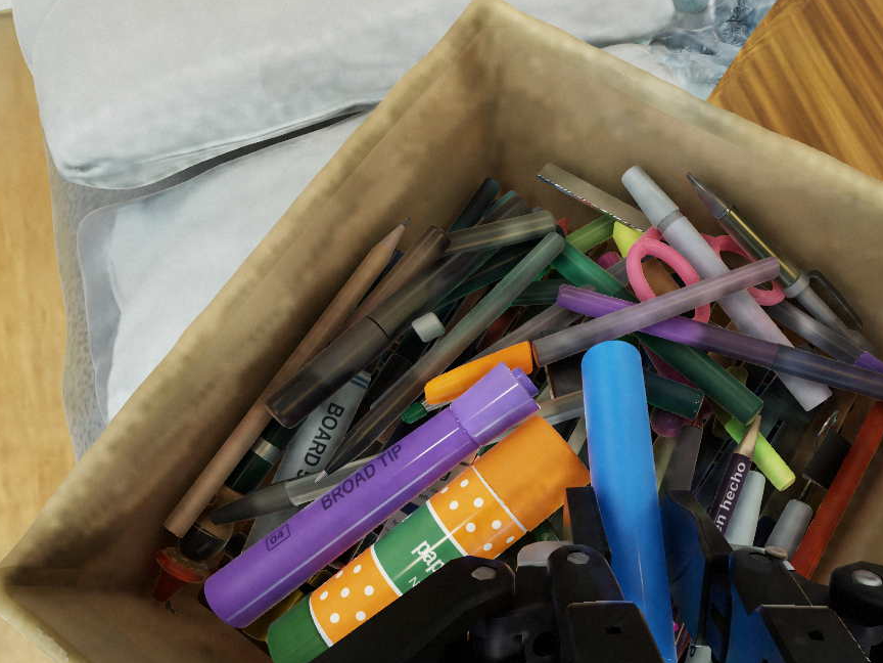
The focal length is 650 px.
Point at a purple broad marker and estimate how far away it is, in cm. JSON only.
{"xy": [386, 486], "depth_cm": 19.2}
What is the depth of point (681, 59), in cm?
79.9
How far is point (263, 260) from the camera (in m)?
0.190
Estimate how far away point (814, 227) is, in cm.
22.4
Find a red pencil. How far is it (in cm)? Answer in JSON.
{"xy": [869, 439], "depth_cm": 22.2}
